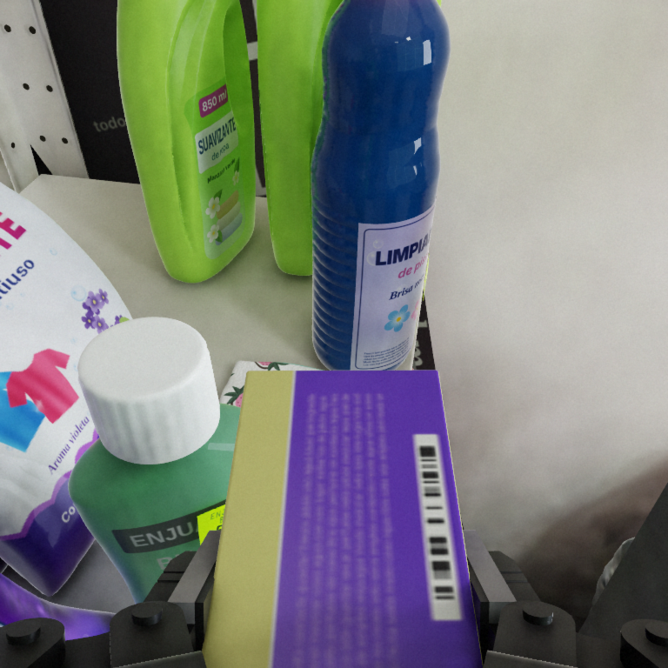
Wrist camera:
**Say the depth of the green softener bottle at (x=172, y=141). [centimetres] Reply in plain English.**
44.8 centimeters or so.

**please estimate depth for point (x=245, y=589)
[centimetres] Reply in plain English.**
I'd estimate 12.2 centimeters.

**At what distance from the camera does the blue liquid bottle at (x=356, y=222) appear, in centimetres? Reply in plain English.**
The camera is 36.2 centimeters from the blue liquid bottle at (x=356, y=222).

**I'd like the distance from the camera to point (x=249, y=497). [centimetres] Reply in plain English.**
Roughly 13.7 centimeters from the viewpoint.

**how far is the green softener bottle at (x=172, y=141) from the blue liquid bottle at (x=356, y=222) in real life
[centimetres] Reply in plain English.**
About 16.8 centimeters, straight-line.

